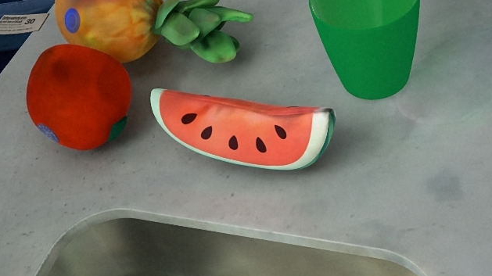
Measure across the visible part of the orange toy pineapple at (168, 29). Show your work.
Actual size ≈ 15.4 cm
Edge pixels: (54, 2), (240, 46)
Size in pixels = √((240 − 54)² + (46 − 2)²) = 191 px
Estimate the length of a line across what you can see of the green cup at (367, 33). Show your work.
Actual size ≈ 7.0 cm
Edge pixels: (326, 51), (419, 11)
Size in pixels = √((419 − 326)² + (51 − 11)²) = 101 px
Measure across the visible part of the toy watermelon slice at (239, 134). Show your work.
Actual size ≈ 4.5 cm
Edge pixels: (236, 164), (243, 100)
Size in pixels = √((243 − 236)² + (164 − 100)²) = 64 px
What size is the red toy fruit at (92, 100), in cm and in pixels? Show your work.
Actual size ≈ 7.8 cm
Edge pixels: (27, 84), (128, 110)
Size in pixels = √((128 − 27)² + (110 − 84)²) = 104 px
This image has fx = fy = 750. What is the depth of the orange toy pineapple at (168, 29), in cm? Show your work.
Depth = focal length × actual size ÷ size in pixels = 750 × 15.4 ÷ 191 = 60.5 cm
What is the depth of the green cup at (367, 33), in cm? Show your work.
Depth = focal length × actual size ÷ size in pixels = 750 × 7.0 ÷ 101 = 52.0 cm
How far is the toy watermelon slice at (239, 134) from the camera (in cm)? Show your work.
Depth = focal length × actual size ÷ size in pixels = 750 × 4.5 ÷ 64 = 52.7 cm
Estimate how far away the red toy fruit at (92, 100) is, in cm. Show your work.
Depth = focal length × actual size ÷ size in pixels = 750 × 7.8 ÷ 104 = 56.2 cm
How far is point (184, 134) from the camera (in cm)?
51.6
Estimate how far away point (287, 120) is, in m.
0.486
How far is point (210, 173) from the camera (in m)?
0.534
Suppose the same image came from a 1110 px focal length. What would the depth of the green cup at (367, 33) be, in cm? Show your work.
Depth = focal length × actual size ÷ size in pixels = 1110 × 7.0 ÷ 101 = 76.9 cm
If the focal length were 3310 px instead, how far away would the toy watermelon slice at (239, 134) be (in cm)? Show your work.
Depth = focal length × actual size ÷ size in pixels = 3310 × 4.5 ÷ 64 = 232.7 cm
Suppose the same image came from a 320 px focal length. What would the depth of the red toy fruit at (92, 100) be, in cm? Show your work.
Depth = focal length × actual size ÷ size in pixels = 320 × 7.8 ÷ 104 = 24.0 cm
